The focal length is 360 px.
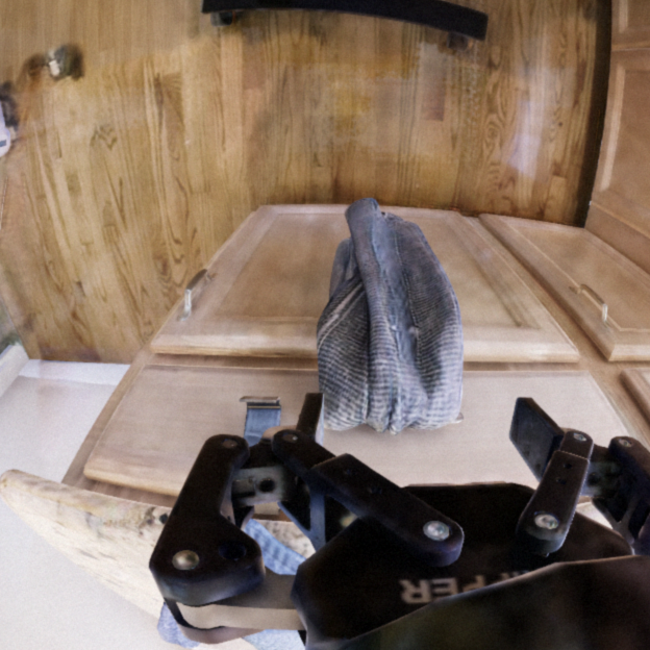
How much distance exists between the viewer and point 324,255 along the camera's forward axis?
56.5cm

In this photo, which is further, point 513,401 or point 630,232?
point 630,232

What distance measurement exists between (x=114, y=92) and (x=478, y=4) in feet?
3.337

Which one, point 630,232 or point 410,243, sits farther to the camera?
point 630,232

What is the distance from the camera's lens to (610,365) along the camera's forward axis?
344mm

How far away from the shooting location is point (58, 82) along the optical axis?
74.6 cm

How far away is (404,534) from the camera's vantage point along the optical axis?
0.205 ft

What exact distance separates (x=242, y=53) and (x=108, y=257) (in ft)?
2.539

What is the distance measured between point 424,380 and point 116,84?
112.9cm

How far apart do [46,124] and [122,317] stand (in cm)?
75.7

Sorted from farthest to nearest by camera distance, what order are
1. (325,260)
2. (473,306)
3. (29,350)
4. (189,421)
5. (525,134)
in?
1. (29,350)
2. (525,134)
3. (325,260)
4. (473,306)
5. (189,421)

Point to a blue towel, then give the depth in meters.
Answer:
(403, 358), 0.256 meters

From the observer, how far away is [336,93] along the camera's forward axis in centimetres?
79.7

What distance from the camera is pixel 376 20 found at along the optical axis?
0.679 meters

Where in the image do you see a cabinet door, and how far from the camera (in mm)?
[613,299], 455 mm

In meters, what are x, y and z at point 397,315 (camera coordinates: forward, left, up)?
(0.288, -0.058, 0.008)

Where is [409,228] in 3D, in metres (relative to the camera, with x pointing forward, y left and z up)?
(0.453, -0.109, 0.126)

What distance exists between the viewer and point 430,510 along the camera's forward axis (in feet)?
0.224

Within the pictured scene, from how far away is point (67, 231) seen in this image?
102.9 centimetres
